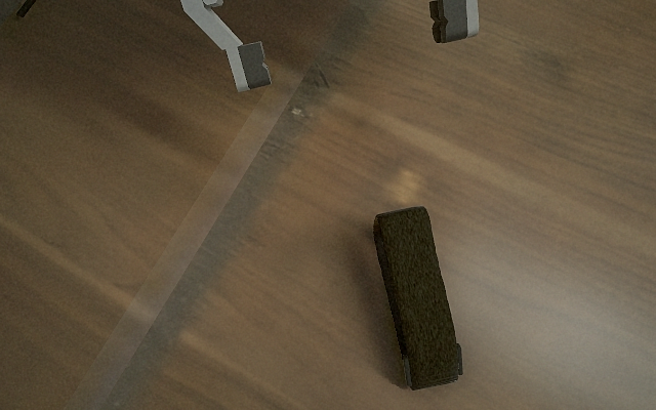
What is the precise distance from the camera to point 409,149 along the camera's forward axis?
271mm

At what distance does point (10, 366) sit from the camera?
24.6cm

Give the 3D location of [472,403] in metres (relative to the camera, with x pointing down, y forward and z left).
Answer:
(0.103, 0.228, -0.075)

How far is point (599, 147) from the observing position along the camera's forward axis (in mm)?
265

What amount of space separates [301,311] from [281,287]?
0.02 metres

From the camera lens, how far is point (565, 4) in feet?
0.97

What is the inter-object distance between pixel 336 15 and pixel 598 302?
0.24 meters

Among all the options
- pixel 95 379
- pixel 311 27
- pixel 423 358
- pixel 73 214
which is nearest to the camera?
pixel 423 358

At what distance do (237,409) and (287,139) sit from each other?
0.16 metres

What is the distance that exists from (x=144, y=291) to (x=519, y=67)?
0.27 metres

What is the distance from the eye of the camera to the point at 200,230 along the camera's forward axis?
0.26m

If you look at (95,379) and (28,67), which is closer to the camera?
(95,379)

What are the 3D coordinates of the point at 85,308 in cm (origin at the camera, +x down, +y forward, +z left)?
(6.0, 25.3, 14.1)

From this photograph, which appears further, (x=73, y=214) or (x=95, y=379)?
(x=73, y=214)

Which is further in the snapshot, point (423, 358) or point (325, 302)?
point (325, 302)

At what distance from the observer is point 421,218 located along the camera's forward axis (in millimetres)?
209

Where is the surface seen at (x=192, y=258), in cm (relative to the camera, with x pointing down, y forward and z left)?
(3.2, 25.8, 8.0)

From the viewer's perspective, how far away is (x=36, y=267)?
26.2 centimetres

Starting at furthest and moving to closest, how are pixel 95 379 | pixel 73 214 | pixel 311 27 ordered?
1. pixel 311 27
2. pixel 73 214
3. pixel 95 379

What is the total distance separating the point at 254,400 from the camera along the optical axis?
0.23 metres

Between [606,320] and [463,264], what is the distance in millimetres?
79

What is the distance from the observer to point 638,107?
0.27 m

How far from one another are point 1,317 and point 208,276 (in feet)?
0.40
